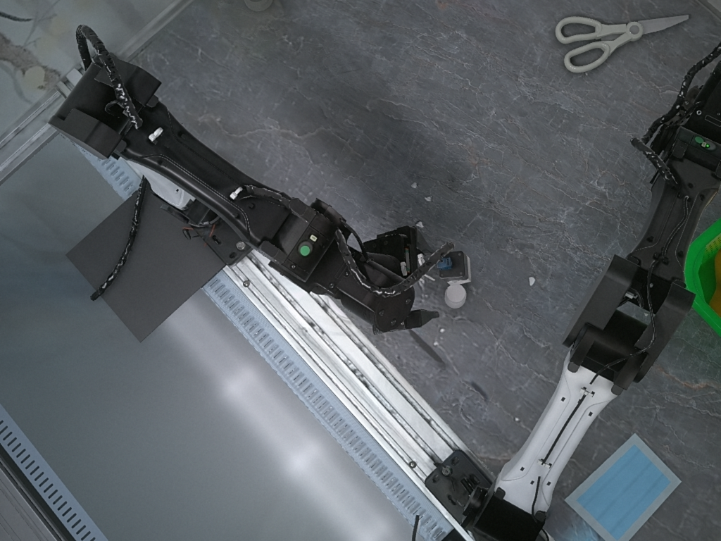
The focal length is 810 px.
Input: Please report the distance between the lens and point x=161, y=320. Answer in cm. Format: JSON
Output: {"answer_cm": 120}
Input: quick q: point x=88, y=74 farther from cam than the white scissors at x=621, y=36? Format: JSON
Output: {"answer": false}
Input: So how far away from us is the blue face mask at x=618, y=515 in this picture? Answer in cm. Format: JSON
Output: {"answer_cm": 110}
